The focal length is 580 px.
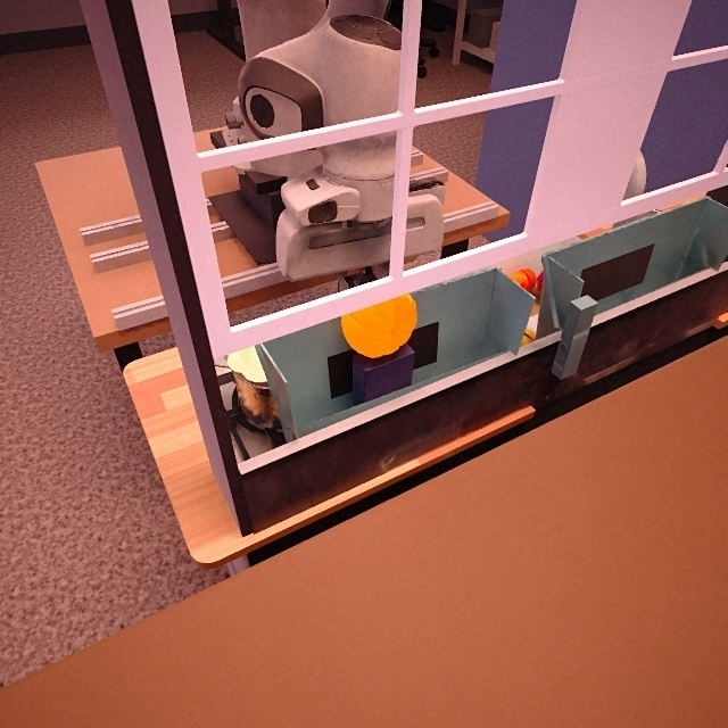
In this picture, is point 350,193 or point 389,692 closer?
point 389,692

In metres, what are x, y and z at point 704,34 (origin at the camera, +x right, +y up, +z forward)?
(0.654, 0.632, 1.110)

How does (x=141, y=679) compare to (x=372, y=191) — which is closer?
(x=141, y=679)

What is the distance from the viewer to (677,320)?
70.7cm

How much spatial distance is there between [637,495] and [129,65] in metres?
0.362

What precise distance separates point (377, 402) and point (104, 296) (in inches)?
18.32

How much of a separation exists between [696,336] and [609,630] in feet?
1.967

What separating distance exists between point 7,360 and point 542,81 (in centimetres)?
154.1

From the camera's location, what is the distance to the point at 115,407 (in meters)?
1.353

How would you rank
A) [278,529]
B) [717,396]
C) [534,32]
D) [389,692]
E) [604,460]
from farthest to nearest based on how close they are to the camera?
[534,32] → [278,529] → [717,396] → [604,460] → [389,692]

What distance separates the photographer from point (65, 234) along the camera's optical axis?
893mm

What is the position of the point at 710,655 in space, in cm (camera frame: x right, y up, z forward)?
(17.4, -14.7, 29.1)

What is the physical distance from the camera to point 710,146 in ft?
3.842

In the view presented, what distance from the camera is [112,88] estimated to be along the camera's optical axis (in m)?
0.301

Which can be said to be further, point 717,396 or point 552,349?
point 552,349

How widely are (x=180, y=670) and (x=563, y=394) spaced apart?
1.710 feet

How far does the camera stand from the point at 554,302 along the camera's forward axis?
588mm

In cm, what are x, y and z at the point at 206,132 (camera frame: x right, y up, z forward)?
(-32.2, 47.4, 118.3)

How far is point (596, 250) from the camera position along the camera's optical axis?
0.612 metres

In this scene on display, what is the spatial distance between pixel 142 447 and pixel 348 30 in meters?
1.015

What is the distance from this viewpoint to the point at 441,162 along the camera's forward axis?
2330 mm

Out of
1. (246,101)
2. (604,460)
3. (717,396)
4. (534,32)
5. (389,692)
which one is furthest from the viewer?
(534,32)

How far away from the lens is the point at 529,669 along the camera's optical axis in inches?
11.23
